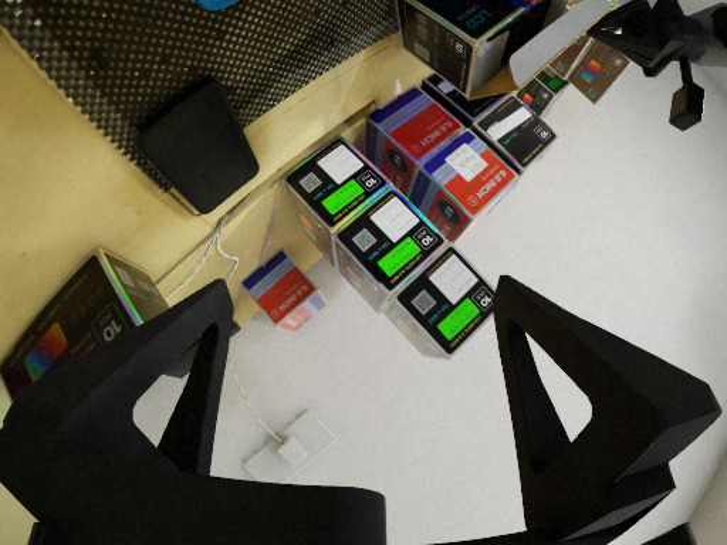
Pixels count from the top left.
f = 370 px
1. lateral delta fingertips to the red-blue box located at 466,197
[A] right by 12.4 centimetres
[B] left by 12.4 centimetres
[A] right by 12.4 centimetres
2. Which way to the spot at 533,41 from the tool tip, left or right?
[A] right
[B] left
[A] right
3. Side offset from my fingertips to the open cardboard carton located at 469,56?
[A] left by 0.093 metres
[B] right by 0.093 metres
[B] right by 0.093 metres
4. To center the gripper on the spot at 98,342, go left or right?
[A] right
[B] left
[B] left
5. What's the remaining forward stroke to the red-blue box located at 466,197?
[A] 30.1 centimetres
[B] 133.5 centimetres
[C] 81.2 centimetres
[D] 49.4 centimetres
[A] 30.1 centimetres
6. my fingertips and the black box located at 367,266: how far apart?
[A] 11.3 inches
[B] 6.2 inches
[A] 11.3 inches
